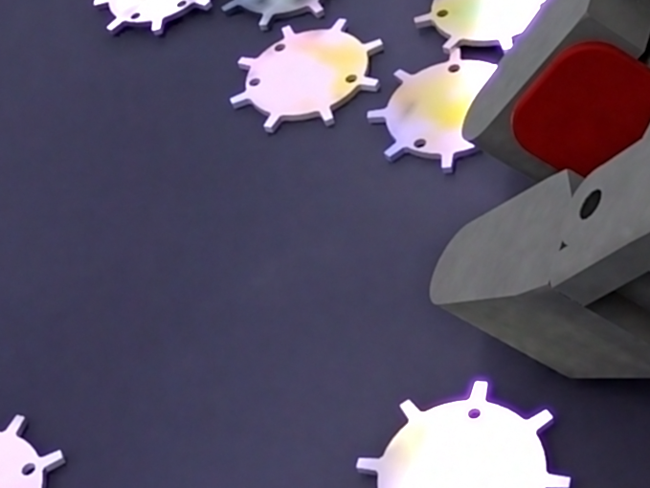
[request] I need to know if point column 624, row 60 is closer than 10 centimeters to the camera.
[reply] No
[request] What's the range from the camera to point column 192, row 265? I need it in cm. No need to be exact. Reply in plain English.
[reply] Somewhere near 34 centimeters.
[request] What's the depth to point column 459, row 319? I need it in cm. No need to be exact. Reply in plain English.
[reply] About 30 centimeters.
